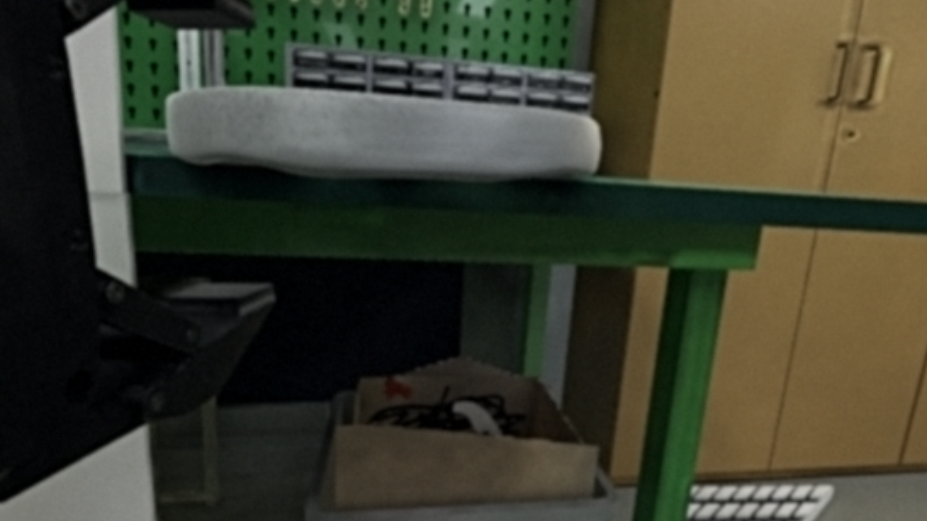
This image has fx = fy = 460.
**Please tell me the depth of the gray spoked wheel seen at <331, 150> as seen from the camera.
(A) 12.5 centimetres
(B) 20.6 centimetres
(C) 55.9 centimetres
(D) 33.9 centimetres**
(B) 20.6 centimetres

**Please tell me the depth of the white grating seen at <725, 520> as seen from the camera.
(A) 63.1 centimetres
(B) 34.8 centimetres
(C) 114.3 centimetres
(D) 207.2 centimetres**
(C) 114.3 centimetres

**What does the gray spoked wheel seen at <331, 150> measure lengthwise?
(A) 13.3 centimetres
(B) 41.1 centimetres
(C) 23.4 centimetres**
(C) 23.4 centimetres

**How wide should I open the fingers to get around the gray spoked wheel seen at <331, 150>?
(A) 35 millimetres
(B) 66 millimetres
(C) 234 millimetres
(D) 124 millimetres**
(A) 35 millimetres

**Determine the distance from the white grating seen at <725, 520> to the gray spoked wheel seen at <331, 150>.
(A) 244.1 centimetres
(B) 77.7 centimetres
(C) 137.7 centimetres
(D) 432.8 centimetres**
(C) 137.7 centimetres

